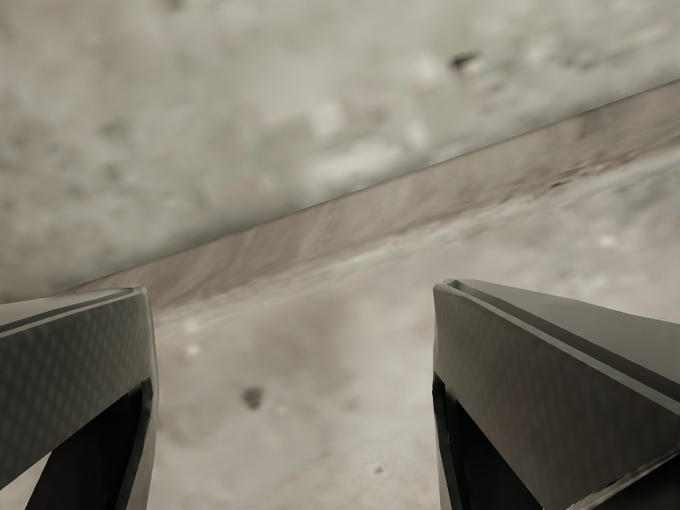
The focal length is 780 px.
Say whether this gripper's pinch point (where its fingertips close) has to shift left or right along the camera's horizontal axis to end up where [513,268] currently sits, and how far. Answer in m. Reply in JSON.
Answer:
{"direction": "right", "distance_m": 0.033}

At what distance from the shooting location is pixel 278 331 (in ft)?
0.438

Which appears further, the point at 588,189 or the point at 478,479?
the point at 588,189

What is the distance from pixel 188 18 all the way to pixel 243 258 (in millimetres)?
48

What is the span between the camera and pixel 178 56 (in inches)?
5.97

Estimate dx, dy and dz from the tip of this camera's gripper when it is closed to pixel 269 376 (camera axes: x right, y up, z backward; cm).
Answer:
(-0.8, -1.1, -5.0)

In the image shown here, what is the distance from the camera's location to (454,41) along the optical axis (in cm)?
15.1

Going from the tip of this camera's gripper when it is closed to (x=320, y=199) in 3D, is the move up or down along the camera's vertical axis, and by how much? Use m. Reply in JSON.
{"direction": "up", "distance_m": 0.023}

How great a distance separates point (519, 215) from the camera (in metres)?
0.125

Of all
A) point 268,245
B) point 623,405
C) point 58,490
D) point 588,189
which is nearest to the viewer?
point 623,405

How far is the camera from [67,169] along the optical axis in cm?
16.1

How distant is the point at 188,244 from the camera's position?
16.8 centimetres

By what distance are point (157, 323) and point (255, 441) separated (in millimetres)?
29

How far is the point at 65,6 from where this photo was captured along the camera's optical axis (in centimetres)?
14.8

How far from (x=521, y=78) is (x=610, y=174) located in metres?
0.040

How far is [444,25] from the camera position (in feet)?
0.491

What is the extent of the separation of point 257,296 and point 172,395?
0.026 m

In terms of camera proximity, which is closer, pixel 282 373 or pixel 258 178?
pixel 282 373

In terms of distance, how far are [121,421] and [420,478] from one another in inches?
3.27

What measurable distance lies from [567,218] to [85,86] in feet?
0.315

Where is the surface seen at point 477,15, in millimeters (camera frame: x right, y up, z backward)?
(26, 46, -149)

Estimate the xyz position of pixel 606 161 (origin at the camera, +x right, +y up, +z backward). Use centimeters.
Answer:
(4.3, 1.5, -12.4)

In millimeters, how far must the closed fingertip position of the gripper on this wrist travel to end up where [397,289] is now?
46

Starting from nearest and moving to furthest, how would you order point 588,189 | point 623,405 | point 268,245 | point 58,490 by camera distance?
1. point 623,405
2. point 58,490
3. point 588,189
4. point 268,245

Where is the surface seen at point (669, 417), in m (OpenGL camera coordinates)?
(0.012, -0.006, -0.028)

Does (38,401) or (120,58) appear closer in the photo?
(38,401)

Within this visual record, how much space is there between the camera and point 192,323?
133 mm
